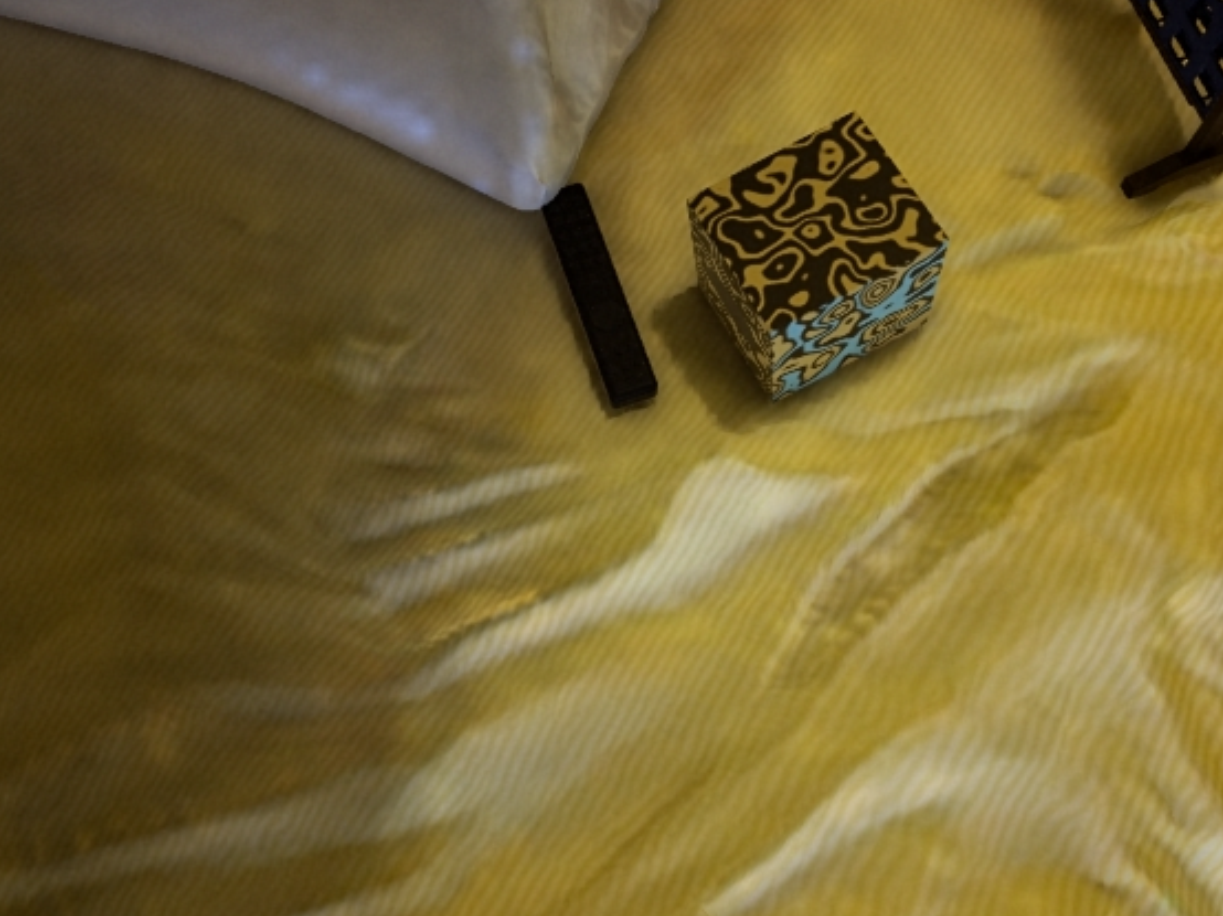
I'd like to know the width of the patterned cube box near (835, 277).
15.7 centimeters
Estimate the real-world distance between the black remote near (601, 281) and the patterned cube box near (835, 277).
18.0 centimeters
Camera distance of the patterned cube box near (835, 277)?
68.1 centimeters
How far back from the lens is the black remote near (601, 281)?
78.3 centimeters
